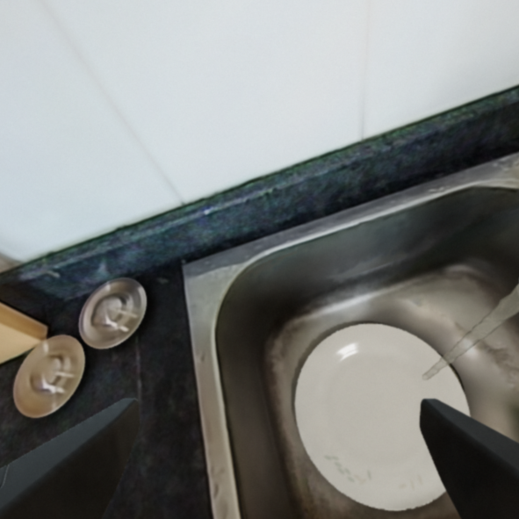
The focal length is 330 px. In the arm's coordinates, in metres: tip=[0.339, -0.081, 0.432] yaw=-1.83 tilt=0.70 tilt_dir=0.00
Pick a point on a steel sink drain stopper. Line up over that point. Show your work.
Steel sink drain stopper: at (61, 357)
Spot straight below the gripper: (334, 428)
Offset right in the picture ~ -0.286 m
Offset up in the picture ~ 0.070 m
Picture right, in the arm's axes = (cos(yaw), sin(yaw)) = (cos(-1.83), sin(-1.83)) = (-0.256, -0.967)
Picture up, in the arm's axes = (-sin(yaw), cos(yaw)) = (0.967, -0.256)
Move = offset right * picture right + offset up * picture up = -0.286 * (-0.256, -0.967) + 0.070 * (0.967, -0.256) = (0.141, 0.259) m
Goal = tip + move = (0.339, -0.081) + (0.141, 0.259) = (0.480, 0.178) m
Distance to move = sqrt(0.141**2 + 0.259**2) = 0.295 m
Lined up already (within 0.02 m)? 0.295 >= 0.02, so no
